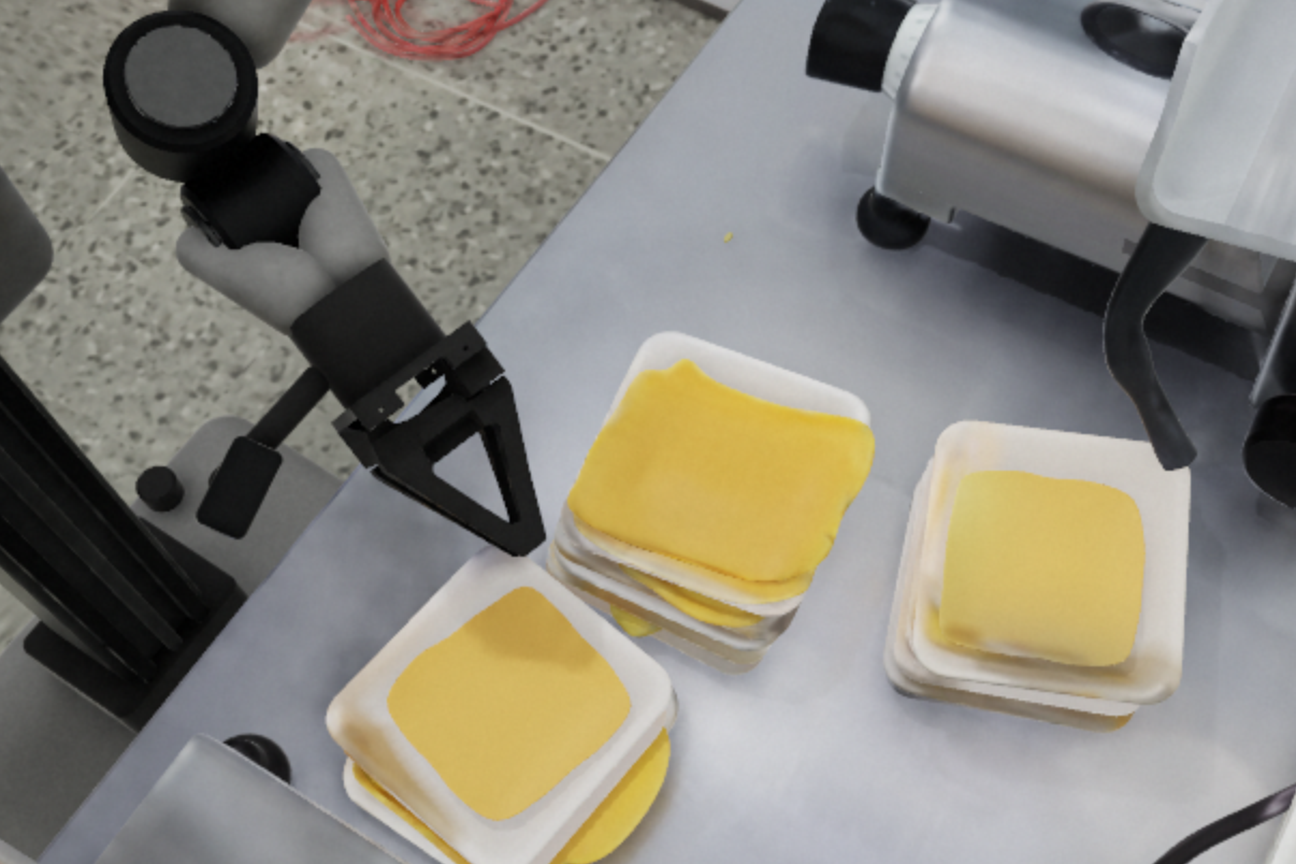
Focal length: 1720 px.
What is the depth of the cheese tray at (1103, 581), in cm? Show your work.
Physical size ≈ 12.7 cm
Opposite edges: (924, 546), (1186, 578)
Size in the image = sqrt((1186 - 924)^2 + (578 - 546)^2) = 264 px
Depth = focal length * physical size / size in the image = 1720 * 12.7 / 264 = 82.7 cm
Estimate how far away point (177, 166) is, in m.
0.766
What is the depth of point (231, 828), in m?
0.787
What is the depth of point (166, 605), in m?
1.529
